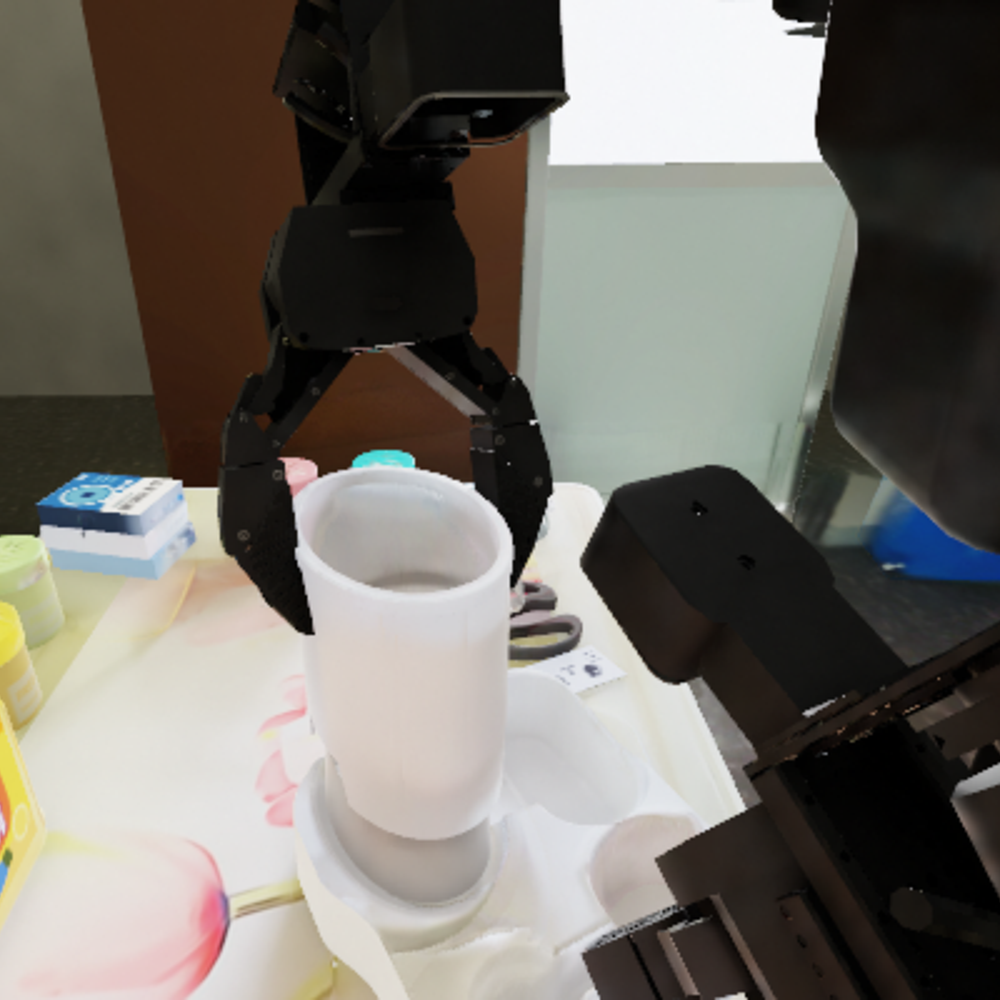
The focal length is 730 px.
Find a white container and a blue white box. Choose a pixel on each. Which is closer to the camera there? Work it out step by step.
White container: pixel (406, 568), depth ≈ 39.7 cm
Blue white box: pixel (131, 543), depth ≈ 67.1 cm
Comparison: 39.7 < 67.1
Closer to the camera: white container
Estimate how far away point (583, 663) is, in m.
0.567
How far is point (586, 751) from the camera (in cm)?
46.5
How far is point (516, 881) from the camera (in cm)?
35.7
